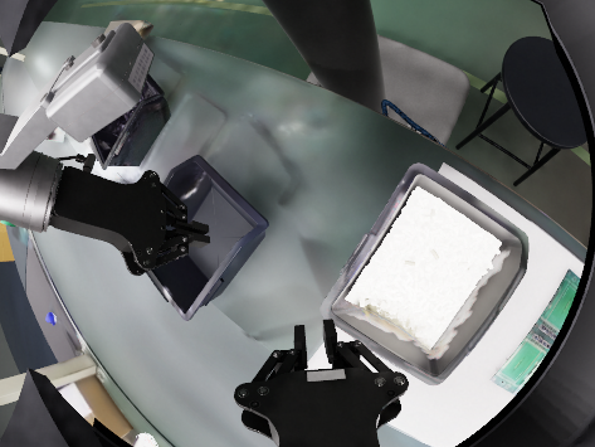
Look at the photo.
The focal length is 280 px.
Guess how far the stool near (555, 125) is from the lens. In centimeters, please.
40.5cm, roughly.
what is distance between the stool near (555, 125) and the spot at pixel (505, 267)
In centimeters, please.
approx 51.6cm
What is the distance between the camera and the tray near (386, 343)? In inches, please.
Close to 8.7in.
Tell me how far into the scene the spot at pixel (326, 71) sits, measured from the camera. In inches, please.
About 14.9in from the camera.
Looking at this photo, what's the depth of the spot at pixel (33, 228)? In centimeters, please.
About 13.2cm.
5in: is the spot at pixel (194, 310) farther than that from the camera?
Yep
